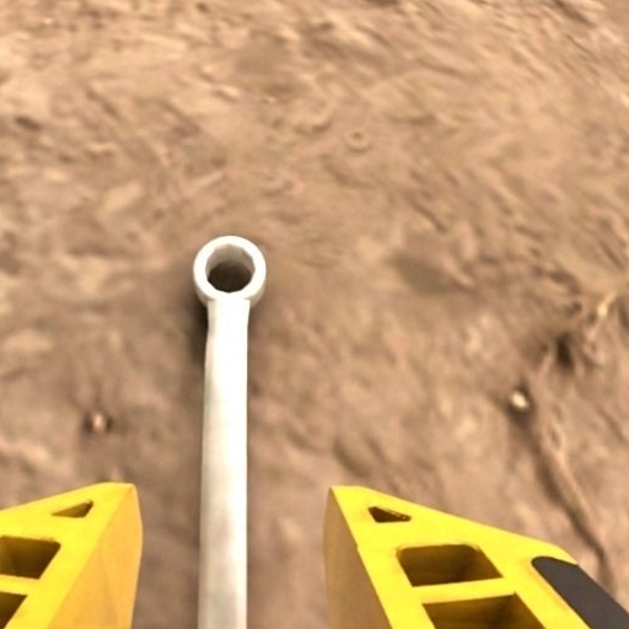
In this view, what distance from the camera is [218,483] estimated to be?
108mm

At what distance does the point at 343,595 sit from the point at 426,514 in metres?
0.02

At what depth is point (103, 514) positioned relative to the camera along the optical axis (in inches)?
2.98

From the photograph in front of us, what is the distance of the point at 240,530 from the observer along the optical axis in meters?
0.11

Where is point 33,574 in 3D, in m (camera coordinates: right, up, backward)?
(-0.036, -0.035, -0.070)

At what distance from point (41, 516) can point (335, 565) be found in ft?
0.14

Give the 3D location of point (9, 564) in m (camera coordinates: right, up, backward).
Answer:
(-0.039, -0.034, -0.069)

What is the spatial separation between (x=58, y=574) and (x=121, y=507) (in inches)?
0.83

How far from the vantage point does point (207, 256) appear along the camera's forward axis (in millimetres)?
131

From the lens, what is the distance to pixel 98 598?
68mm

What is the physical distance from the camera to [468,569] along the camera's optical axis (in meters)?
0.07

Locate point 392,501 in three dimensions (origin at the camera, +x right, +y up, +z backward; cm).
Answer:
(1.2, -2.7, -8.5)

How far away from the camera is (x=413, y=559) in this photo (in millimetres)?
73

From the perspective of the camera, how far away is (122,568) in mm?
81

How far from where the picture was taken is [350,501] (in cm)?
8.5
